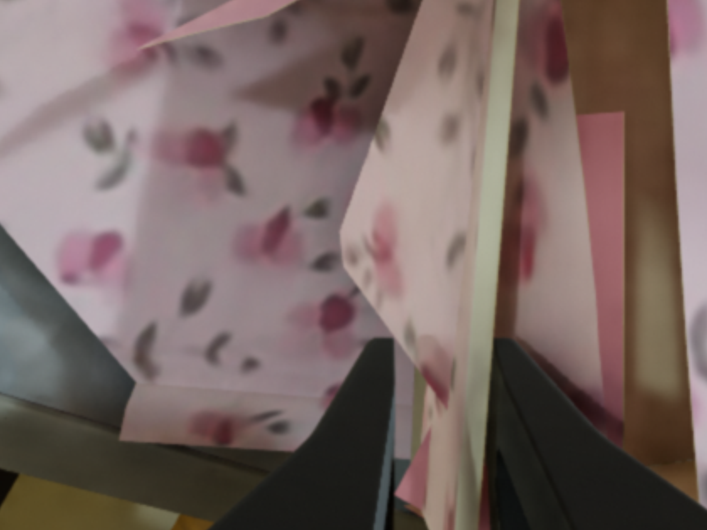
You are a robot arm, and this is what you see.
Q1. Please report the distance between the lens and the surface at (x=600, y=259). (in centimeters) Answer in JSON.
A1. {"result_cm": 13.4}

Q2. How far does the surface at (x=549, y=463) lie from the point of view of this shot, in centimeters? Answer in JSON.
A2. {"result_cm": 10.5}

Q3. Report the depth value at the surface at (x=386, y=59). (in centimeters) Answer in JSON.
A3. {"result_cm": 21.1}

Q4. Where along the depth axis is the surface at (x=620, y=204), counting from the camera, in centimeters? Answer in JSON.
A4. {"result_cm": 13.0}

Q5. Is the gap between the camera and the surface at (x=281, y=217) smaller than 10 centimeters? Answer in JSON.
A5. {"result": false}

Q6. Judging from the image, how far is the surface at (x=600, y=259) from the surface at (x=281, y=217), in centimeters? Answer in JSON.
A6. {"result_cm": 9.1}

